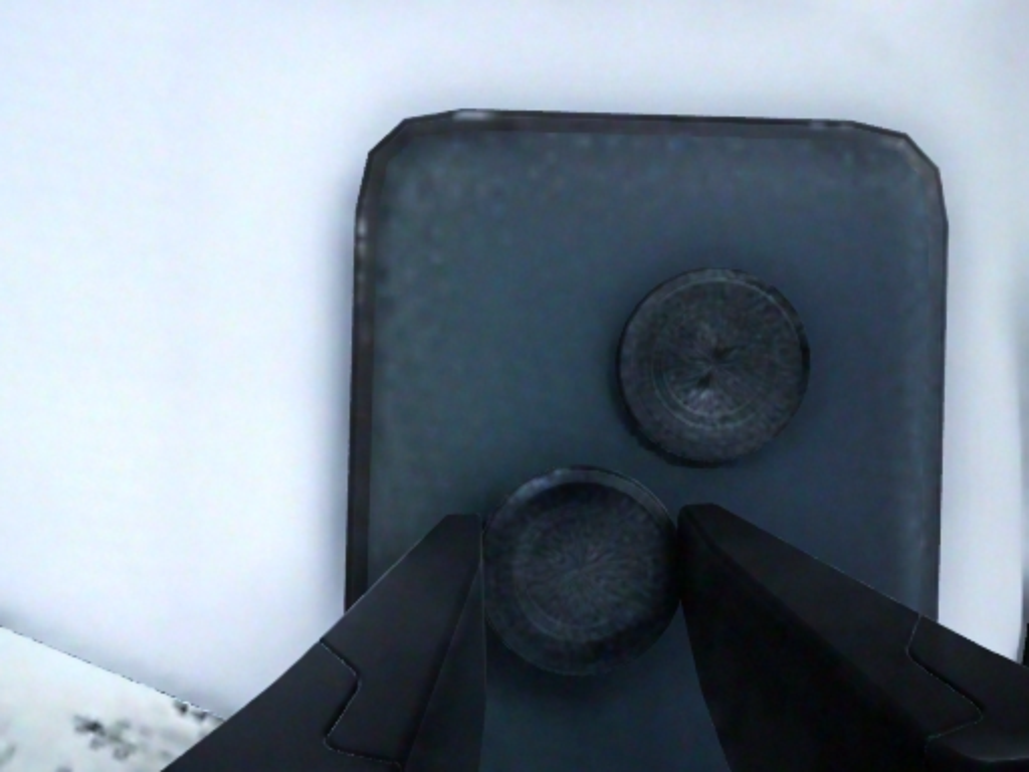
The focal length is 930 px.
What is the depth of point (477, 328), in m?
0.122
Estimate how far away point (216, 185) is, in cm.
13.0
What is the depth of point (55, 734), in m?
0.127
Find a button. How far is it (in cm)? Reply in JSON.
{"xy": [575, 559], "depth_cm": 11.0}
